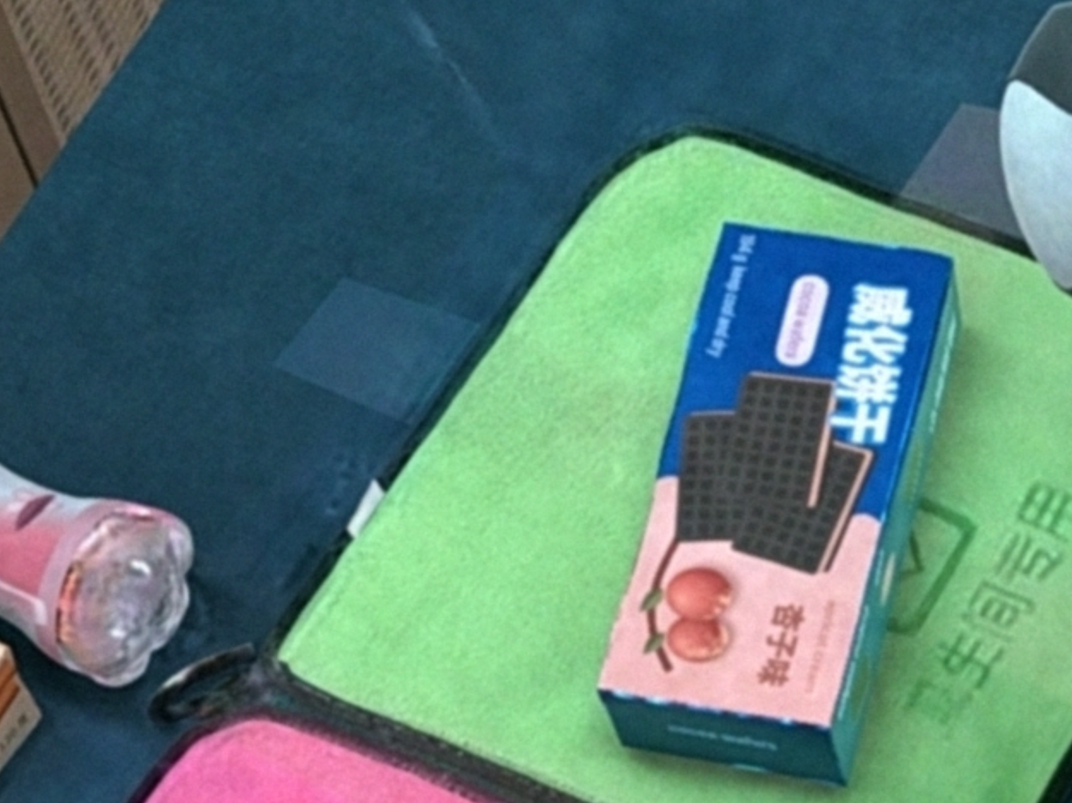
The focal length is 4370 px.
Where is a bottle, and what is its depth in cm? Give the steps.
Pixel: (72, 564)
Opposite edges: (53, 657), (100, 498)
Size in pixels = sqrt((100 - 53)^2 + (657 - 498)^2) = 166 px
Actual size ≈ 6.2 cm
Depth = focal length * actual size / size in pixels = 4370 * 6.2 / 166 = 163.2 cm
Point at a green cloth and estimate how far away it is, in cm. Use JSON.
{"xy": [502, 469], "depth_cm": 170.5}
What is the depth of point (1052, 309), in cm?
172.6
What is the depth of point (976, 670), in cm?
163.7
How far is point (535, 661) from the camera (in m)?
1.656
